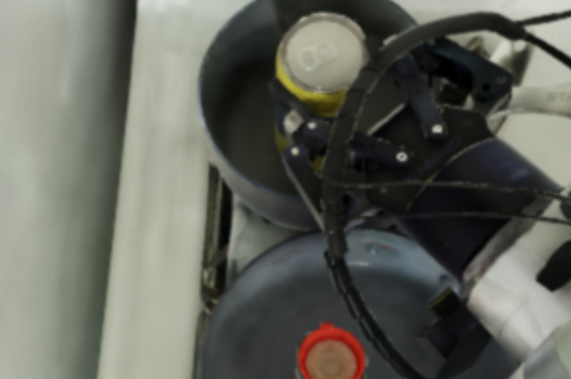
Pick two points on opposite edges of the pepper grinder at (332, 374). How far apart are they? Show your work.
Real span ~ 3.9 cm
Edge pixels: (296, 374), (365, 374)
Apparent span = 365 - 296 = 69 px
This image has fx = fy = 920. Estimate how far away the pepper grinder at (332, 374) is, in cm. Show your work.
Distance from the camera = focal length * real span / apparent span = 920 * 3.9 / 69 = 52.0 cm
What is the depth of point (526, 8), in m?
0.75
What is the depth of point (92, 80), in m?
0.77
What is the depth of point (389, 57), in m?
0.52
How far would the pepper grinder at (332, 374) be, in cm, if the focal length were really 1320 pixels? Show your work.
Distance from the camera = focal length * real span / apparent span = 1320 * 3.9 / 69 = 74.6 cm
